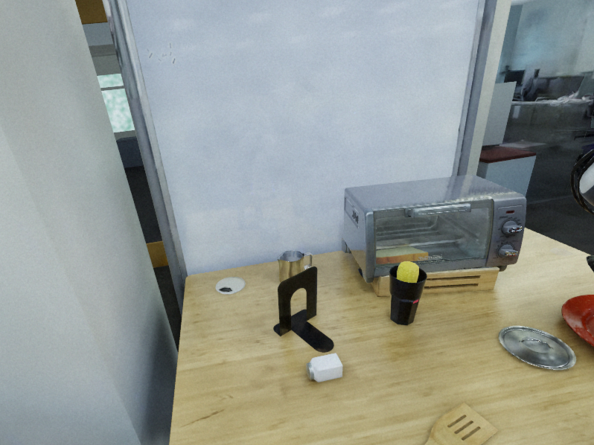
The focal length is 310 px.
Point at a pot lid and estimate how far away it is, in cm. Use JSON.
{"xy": [542, 353], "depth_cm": 61.3}
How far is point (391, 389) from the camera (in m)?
0.585
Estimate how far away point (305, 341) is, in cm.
71.3
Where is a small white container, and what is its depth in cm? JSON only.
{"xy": [333, 368], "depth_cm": 60.3}
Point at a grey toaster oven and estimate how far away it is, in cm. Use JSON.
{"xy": [384, 238], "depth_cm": 76.2}
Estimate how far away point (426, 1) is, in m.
0.862
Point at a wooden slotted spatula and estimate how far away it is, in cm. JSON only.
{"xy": [442, 439], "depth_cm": 49.0}
